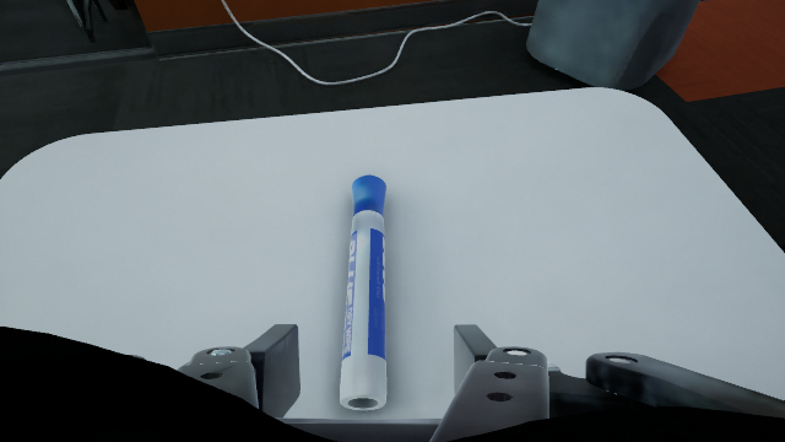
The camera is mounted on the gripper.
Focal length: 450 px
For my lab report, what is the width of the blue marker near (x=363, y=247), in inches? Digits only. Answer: 0.7
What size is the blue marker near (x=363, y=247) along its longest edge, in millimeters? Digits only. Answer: 91
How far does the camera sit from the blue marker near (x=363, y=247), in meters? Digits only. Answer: 0.212
